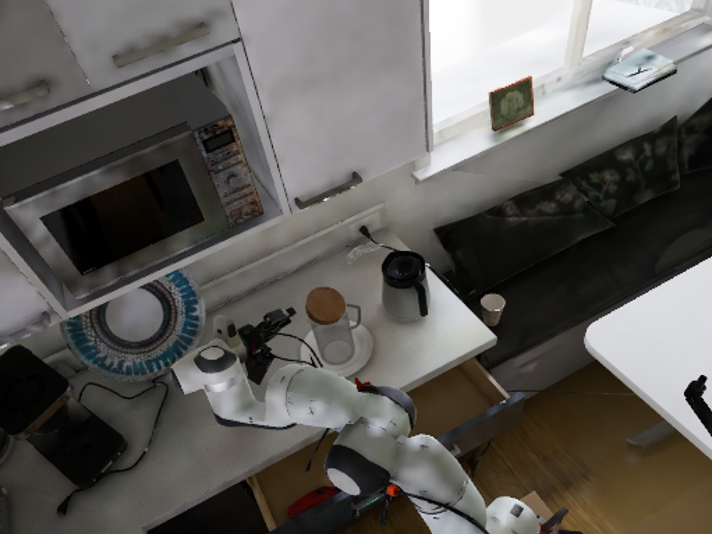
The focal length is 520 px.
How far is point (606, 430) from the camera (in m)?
2.208
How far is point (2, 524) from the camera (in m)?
1.377
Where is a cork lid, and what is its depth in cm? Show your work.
Pixel: (329, 303)
Opposite edges: (305, 306), (345, 306)
Apparent size = 345 - 305 = 40 px
Physical size ≈ 11.4 cm
Depth = focal length · physical size / apparent size = 520 · 11.4 / 40 = 148.2 cm
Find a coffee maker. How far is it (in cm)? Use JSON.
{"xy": [18, 384], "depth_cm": 129.4}
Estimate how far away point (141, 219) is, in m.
1.118
